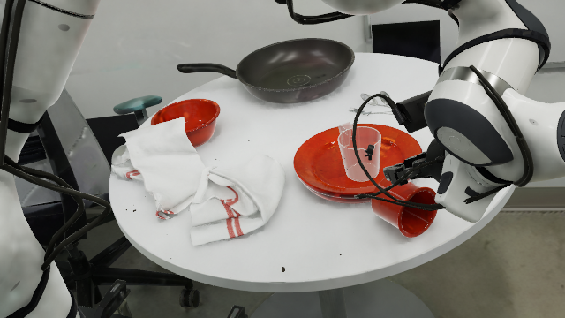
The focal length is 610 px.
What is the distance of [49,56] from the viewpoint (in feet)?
1.54

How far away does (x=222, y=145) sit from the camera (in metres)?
1.40

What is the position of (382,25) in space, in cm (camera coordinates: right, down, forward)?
(31.0, -41.4, 187.2)

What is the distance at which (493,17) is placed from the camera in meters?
0.67

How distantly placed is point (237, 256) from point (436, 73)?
2.524ft

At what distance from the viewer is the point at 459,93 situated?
0.66m

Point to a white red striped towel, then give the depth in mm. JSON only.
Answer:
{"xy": [222, 191], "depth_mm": 1219}

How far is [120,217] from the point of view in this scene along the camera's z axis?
122.1cm

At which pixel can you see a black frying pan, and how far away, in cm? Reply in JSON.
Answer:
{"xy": [317, 57], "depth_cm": 170.0}

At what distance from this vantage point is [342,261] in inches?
40.14

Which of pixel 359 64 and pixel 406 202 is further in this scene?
pixel 359 64

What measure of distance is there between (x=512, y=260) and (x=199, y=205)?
4.073 feet

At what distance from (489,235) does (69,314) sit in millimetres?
1738

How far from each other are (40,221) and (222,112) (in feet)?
2.01

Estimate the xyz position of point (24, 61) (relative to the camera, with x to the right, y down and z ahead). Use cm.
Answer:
(-19.5, -7.4, 45.6)

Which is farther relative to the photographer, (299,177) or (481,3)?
(299,177)

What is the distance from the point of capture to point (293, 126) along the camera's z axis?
4.667 feet

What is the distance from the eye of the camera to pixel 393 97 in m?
1.47

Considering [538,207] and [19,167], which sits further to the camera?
[538,207]
